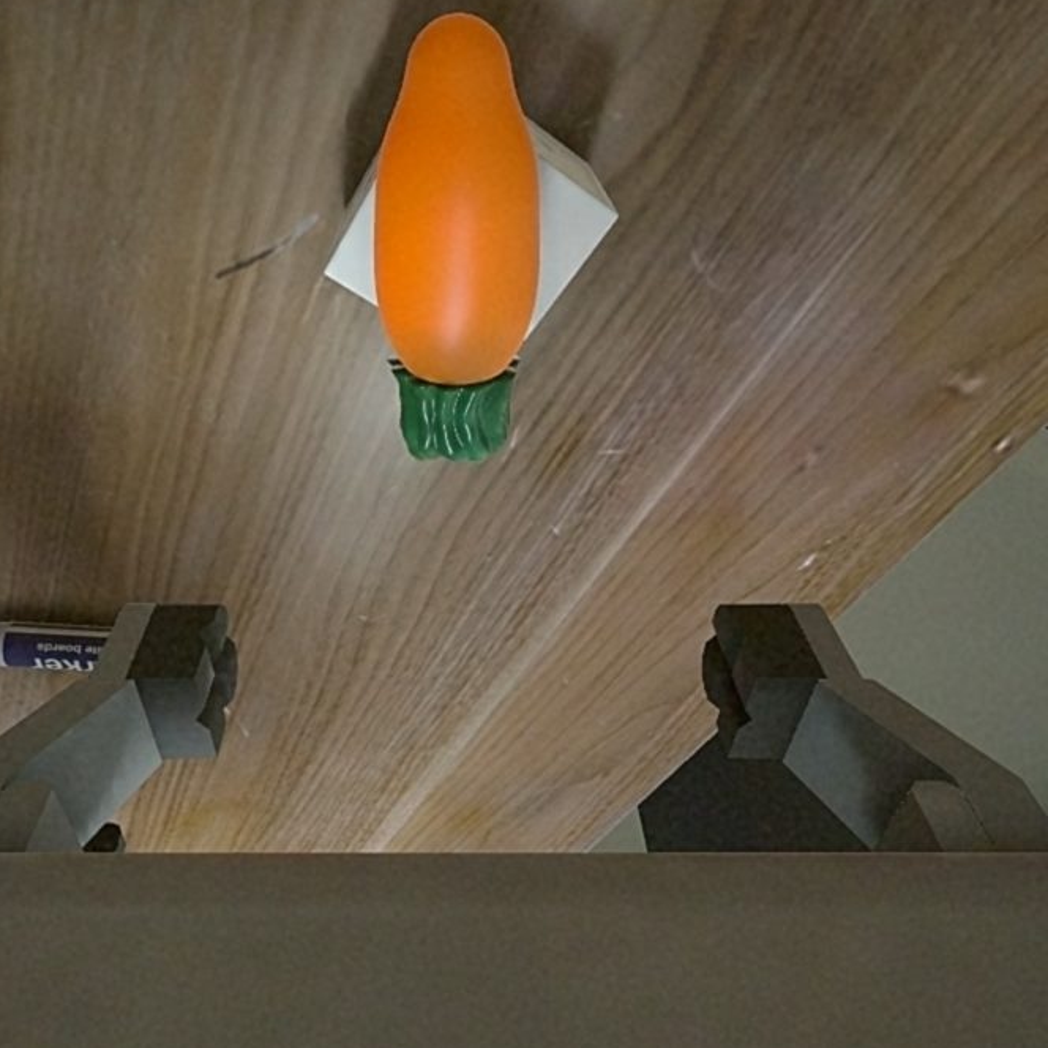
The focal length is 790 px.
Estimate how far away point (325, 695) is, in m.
0.375
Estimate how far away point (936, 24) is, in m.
0.210
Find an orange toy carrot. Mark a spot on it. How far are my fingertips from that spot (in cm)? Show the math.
Where the fingertips would meet: at (470, 627), depth ≈ 12.7 cm
Orange toy carrot: at (472, 117), depth ≈ 15.0 cm
Forward = object depth - fingertip depth = 15.0 - 12.7 = 2.3 cm
Right of the fingertips ≈ 0.1 cm
Down from the fingertips ≈ -9.4 cm
Straight-line distance = sqrt(forward^2 + right^2 + down^2) = sqrt(2.3^2 + 0.1^2 + (-9.4)^2) = 9.7 cm
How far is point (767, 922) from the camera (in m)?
0.071
